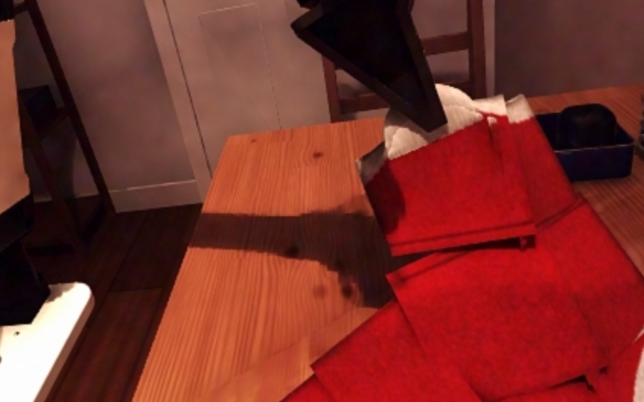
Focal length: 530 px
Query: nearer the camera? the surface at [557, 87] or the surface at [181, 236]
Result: The surface at [557, 87]
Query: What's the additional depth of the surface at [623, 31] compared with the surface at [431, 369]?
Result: 0.773 m
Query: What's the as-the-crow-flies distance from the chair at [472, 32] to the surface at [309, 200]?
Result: 0.844 m
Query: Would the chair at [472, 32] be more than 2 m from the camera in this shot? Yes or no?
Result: No
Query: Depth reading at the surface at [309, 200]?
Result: 0.734 m
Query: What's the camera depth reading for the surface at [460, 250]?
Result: 0.289 m
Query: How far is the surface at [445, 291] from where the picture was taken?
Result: 0.291 m
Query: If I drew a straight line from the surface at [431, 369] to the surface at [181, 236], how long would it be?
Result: 1.857 m
